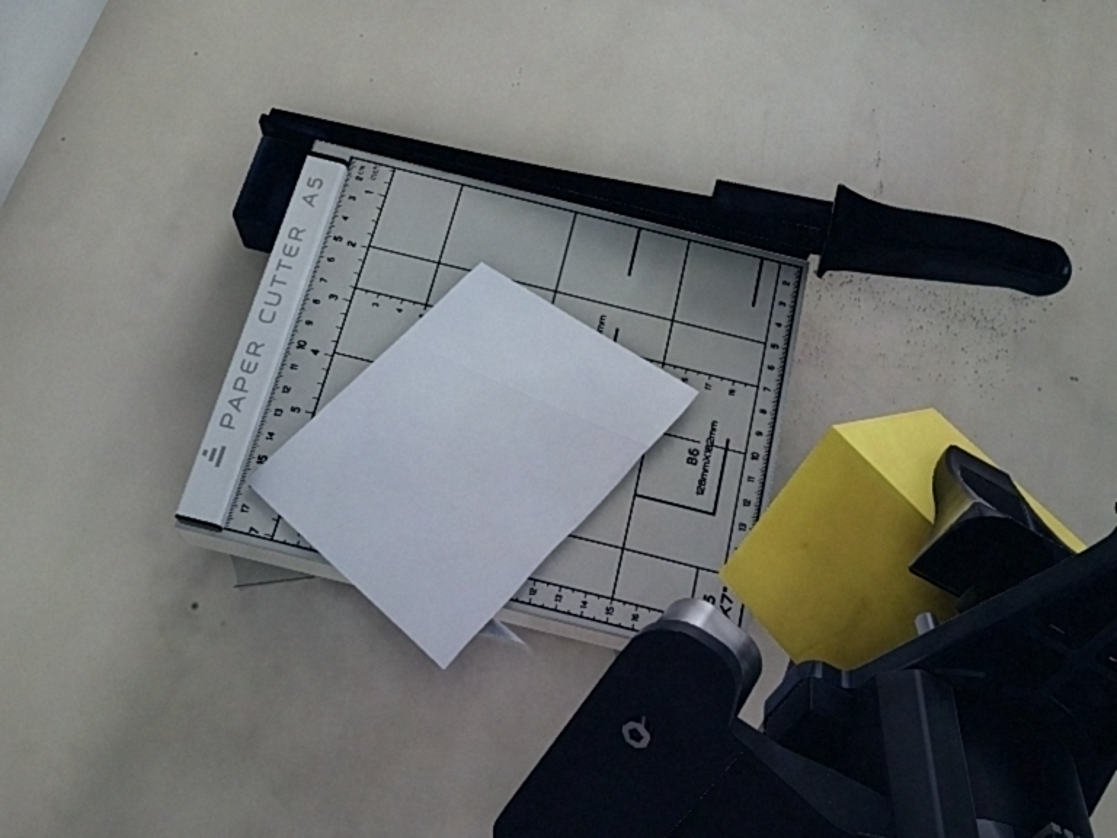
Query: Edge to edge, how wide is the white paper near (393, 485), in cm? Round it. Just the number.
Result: 14
